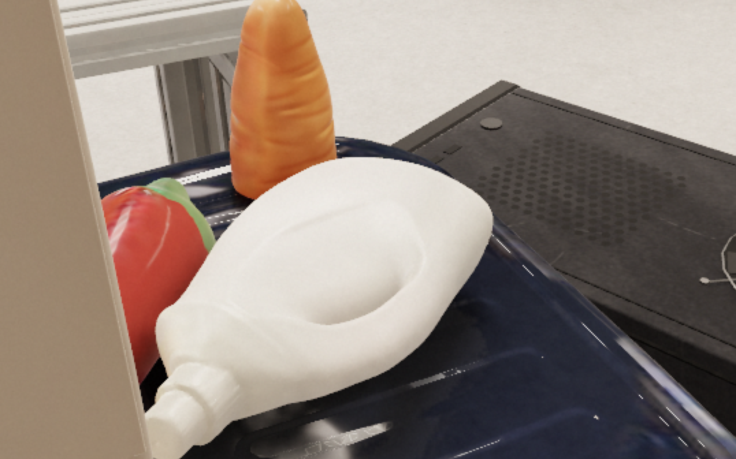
The distance from the camera to the white bottle at pixel column 324, row 323 is 20.0 cm.
Measured from the camera, point column 142, row 390 is 21.6 cm away.
The carrot at pixel column 272, row 130 lies at roughly 26.2 cm from the camera.
Measured from the camera, point column 665, row 426 is 20.3 cm away.
From the lens, point column 636, row 336 is about 52.2 cm away.
Of point column 393, row 264 and point column 257, row 30, the camera is closer to point column 393, row 264.
Relative to the camera, point column 264, row 104 sits at a depth of 25.9 cm.
